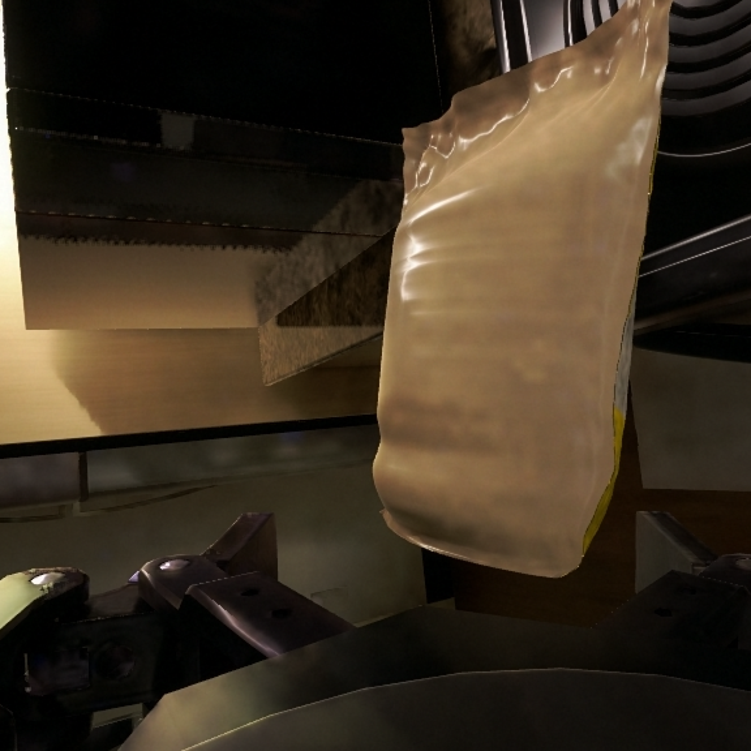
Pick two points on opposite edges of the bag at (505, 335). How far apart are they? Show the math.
True size ≈ 27.6 cm
Opposite edges: (478, 564), (539, 57)
Size in the image = √((539 − 478)² + (564 − 57)²) = 511 px
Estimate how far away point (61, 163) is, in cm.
46.7
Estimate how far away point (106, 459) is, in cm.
106.0
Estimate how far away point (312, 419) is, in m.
1.243
